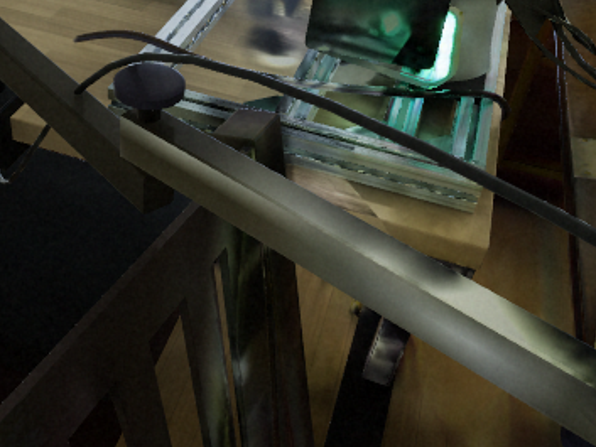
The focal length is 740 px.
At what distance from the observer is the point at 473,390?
157.6cm

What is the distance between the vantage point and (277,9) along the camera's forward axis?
1.088 meters

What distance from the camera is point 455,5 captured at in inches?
33.76

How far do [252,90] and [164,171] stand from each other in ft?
1.882

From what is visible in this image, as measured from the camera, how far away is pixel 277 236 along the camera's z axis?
0.331m

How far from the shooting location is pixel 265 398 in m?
0.574

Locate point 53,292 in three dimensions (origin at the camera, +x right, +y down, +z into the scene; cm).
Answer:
(-43.1, 12.2, 127.5)

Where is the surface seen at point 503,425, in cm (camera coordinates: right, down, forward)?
(39.7, 39.6, 152.1)

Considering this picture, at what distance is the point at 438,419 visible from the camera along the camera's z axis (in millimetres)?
1509

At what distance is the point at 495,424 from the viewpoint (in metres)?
1.521

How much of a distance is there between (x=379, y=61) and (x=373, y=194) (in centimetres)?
19.3

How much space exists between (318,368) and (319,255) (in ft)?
4.171

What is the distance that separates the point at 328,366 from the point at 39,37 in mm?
918

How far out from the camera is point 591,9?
1.161 metres

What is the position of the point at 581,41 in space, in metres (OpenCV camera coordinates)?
(0.274, -0.179, 0.756)

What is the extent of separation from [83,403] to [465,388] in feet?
4.335

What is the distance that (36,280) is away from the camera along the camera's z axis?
1289 mm
